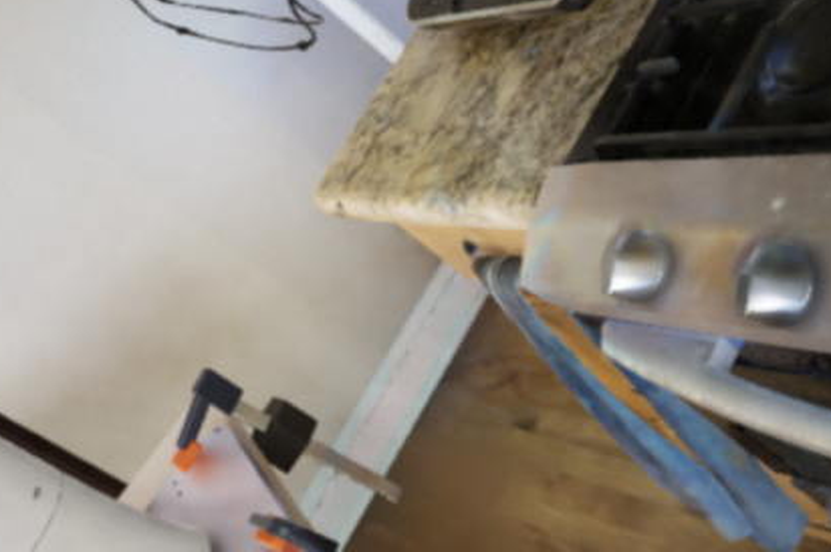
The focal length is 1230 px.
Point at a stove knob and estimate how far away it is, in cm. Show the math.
Position in the image: (783, 303)
Edges: (765, 324), (791, 243)
Apparent span = sqrt((791 - 765)**2 + (324 - 243)**2) = 85 px
Real span ~ 4.7 cm
Distance = focal length * real span / apparent span = 1230 * 4.7 / 85 = 68.0 cm
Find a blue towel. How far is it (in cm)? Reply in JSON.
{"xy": [781, 524], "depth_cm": 123.7}
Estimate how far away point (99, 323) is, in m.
2.318
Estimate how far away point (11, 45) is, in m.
2.212
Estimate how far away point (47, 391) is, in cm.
227.4
